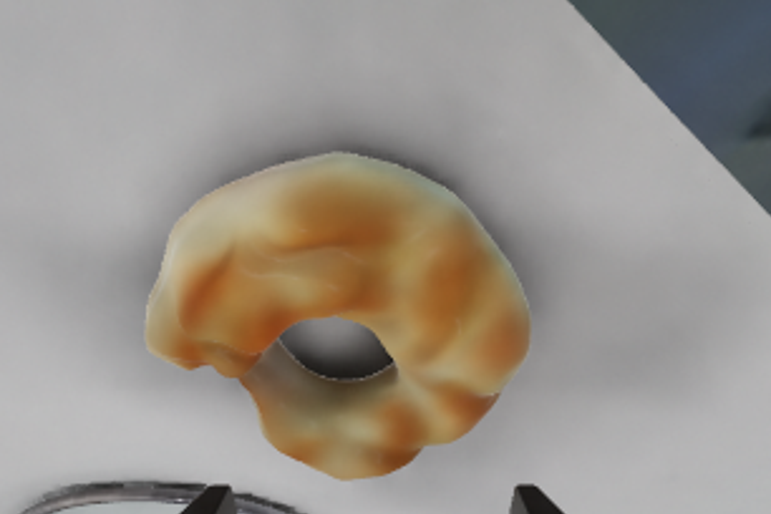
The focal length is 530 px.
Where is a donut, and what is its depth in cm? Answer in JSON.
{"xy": [434, 316], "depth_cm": 12.3}
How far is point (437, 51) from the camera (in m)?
0.106
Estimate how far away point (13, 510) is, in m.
0.237
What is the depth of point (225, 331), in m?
0.122
